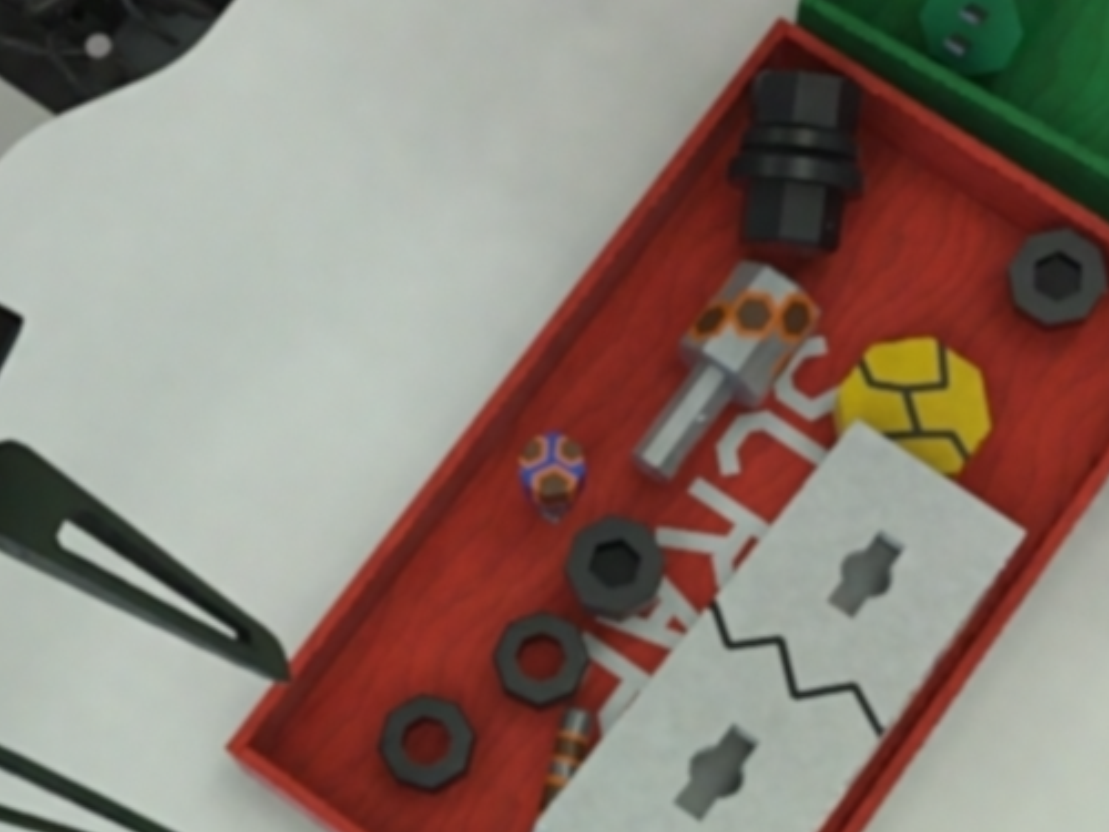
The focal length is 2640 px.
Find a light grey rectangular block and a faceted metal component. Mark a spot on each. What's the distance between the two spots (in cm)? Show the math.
Light grey rectangular block: pixel (784, 742), depth ≈ 63.0 cm
Faceted metal component: pixel (746, 369), depth ≈ 70.0 cm
Difference across the image ≈ 9.3 cm
Depth difference = 70.0 - 63.0 = 7.0 cm
Straight-line distance = √(difference across the image² + depth difference²) = √(9.3² + 7.0²) = 11.6 cm
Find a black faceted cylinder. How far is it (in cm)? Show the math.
Location: (799, 178)
Edge pixels: (796, 71), (796, 257)
Size in the image = 257 - 71 = 186 px
True size ≈ 5.0 cm
Distance from the camera = focal length × true size / size in the image = 2640 × 5.0 / 186 = 71.0 cm
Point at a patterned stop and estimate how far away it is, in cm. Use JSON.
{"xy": [551, 460], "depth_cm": 67.6}
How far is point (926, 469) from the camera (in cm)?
67.7
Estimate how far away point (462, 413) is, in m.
0.730
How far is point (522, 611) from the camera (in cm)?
70.9
